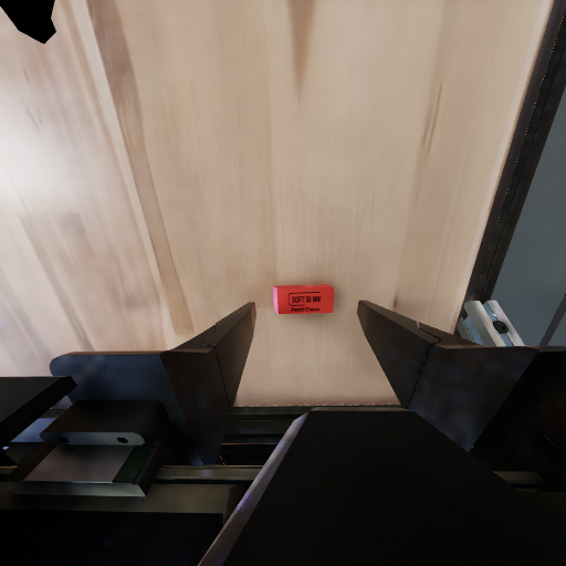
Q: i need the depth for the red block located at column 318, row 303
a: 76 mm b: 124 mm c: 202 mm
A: b
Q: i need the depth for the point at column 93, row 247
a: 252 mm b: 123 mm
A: b
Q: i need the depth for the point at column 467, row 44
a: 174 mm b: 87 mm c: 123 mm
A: b
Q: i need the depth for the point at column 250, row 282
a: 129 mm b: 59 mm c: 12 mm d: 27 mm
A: a
